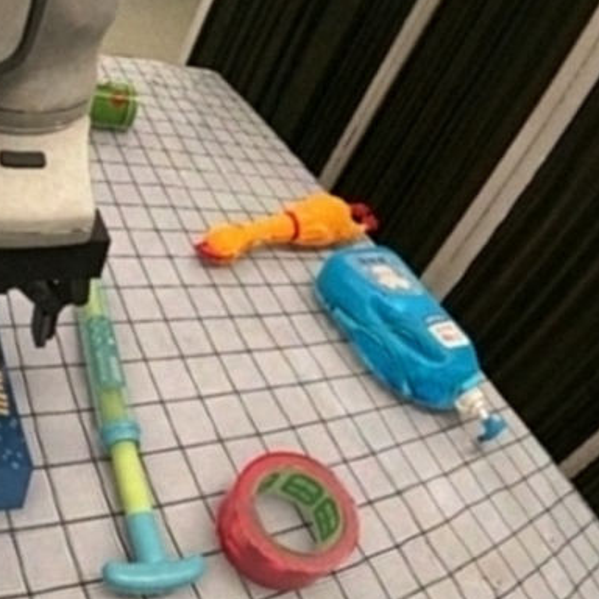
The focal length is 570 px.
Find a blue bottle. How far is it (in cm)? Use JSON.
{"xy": [393, 347], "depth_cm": 60.9}
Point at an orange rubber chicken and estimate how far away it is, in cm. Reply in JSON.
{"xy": [323, 216], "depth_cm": 76.6}
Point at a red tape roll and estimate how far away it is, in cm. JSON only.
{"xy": [283, 467], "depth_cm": 44.1}
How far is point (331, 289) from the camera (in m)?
0.677
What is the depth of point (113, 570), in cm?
33.6
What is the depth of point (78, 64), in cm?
23.8
